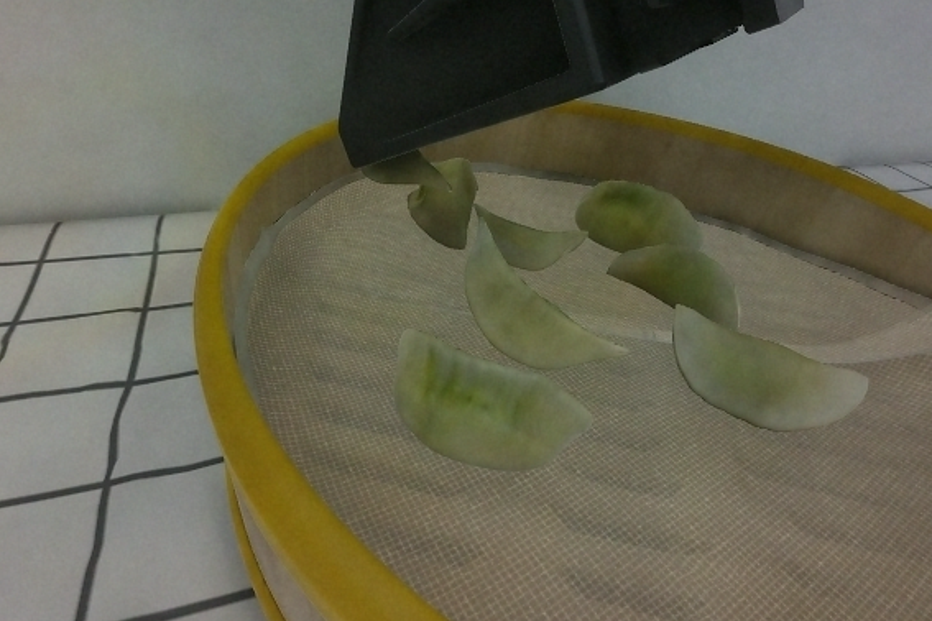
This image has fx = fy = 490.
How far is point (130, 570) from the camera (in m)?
0.129
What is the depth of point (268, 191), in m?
0.170
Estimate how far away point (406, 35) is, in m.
0.101
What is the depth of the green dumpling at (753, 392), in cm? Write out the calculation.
Physical span ≈ 2.6 cm
Endpoints: (743, 420), (773, 341)
Span in the image = √((773 - 743)² + (420 - 341)²) = 85 px
Distance = focal length · physical span / span in the image = 490 · 2.6 / 85 = 15.0 cm
